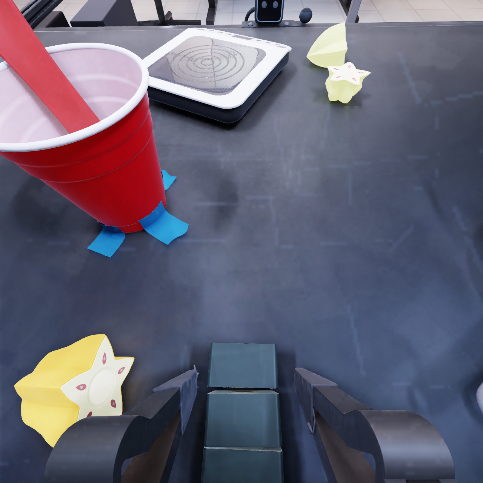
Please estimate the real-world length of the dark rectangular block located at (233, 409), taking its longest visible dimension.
3.6 centimeters

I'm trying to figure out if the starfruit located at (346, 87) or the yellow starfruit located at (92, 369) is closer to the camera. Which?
the yellow starfruit

